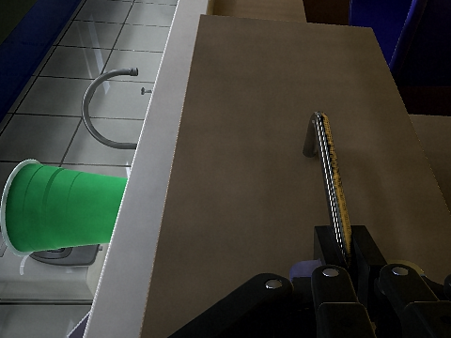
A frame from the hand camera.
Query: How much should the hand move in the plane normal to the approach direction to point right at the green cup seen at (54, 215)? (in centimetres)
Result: 21.8 to the left and 5.4 down
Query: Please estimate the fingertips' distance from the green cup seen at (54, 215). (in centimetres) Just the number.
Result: 28.7
